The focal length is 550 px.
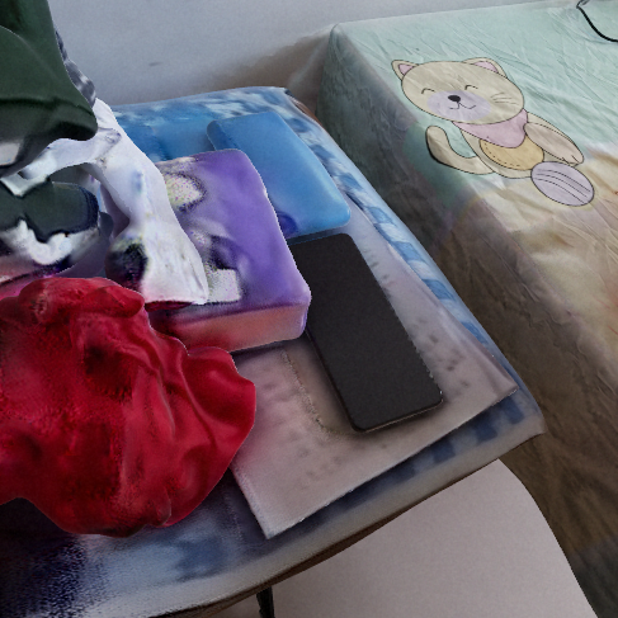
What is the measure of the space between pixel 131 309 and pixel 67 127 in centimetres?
9.8

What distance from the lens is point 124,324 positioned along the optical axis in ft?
0.929

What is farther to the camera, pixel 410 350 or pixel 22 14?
pixel 410 350

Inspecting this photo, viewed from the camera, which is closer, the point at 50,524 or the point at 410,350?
the point at 50,524

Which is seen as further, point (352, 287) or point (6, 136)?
point (352, 287)

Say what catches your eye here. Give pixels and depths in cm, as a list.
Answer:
- black smartphone (363, 381): 35.5 cm
- red cloth (146, 432): 26.4 cm

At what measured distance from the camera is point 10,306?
0.885 ft

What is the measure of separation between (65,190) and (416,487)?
0.887 ft

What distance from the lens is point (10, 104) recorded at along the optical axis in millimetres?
258

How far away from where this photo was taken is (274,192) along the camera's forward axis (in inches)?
16.73

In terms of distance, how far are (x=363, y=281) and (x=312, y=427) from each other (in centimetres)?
11.9

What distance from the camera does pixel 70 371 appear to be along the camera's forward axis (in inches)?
10.45

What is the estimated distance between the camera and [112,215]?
35.2 cm

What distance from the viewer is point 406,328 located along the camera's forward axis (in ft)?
1.295

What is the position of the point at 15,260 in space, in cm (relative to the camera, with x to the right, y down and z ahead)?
(-15.3, -2.5, 28.9)

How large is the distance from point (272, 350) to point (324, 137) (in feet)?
0.797

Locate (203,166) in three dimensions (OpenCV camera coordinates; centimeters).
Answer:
(-7.2, -9.7, 37.8)

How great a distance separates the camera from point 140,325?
0.291m
